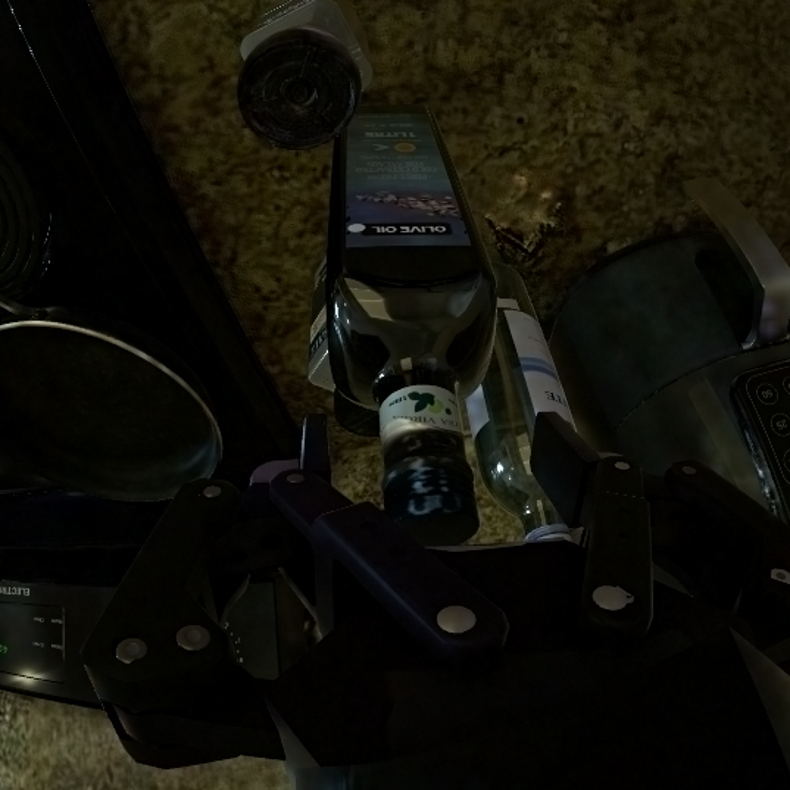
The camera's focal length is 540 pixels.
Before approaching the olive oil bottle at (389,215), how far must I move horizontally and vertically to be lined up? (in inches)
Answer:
left: 0.2; up: 2.6
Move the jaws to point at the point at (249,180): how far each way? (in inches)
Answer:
left: 3.9; up: 3.5
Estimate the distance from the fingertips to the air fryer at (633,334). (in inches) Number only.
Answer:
10.8
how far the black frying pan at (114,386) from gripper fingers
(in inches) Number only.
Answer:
15.7
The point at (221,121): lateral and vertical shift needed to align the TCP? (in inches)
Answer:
left: 4.5; up: 5.3
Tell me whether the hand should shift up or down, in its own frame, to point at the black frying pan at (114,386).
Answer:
down
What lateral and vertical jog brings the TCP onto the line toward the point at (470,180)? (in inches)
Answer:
right: 3.0; up: 3.5
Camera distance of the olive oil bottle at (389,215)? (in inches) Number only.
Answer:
9.6
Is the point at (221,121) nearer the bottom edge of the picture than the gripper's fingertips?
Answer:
no
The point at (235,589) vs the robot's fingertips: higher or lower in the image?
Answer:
lower
